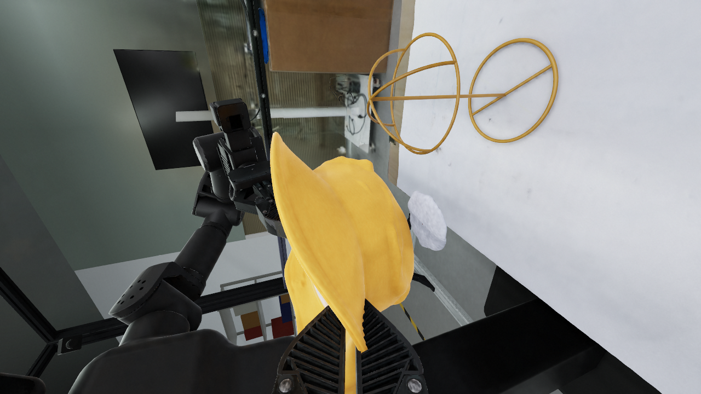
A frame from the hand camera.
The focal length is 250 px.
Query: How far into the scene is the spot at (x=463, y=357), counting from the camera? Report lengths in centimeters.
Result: about 56.3 centimetres
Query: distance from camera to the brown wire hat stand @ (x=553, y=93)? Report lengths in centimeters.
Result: about 35.4 centimetres
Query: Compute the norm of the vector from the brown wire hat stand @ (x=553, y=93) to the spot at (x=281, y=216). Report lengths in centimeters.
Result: about 42.7 centimetres
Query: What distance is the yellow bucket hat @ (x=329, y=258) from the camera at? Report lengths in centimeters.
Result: about 11.4 centimetres
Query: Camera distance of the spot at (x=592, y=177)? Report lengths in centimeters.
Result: about 33.1 centimetres
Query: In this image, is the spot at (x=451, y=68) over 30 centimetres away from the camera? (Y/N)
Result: Y
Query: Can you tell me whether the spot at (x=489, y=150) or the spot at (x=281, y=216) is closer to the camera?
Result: the spot at (x=281, y=216)
